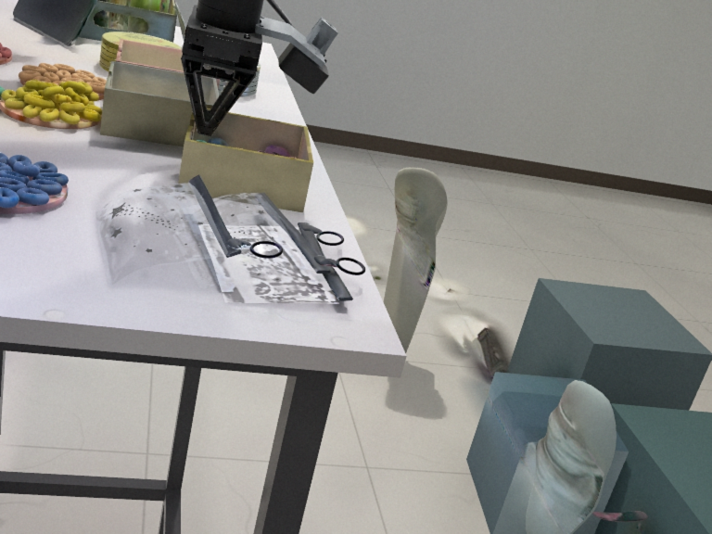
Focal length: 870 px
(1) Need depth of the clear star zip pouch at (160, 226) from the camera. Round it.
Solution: Approximately 64 cm
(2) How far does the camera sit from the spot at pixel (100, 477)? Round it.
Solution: Approximately 177 cm
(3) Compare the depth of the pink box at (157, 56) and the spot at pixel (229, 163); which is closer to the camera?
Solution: The spot at pixel (229, 163)
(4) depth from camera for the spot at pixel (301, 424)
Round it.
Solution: Approximately 65 cm
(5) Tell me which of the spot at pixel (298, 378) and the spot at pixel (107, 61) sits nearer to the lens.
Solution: The spot at pixel (298, 378)
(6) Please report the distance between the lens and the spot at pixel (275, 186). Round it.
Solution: Approximately 78 cm
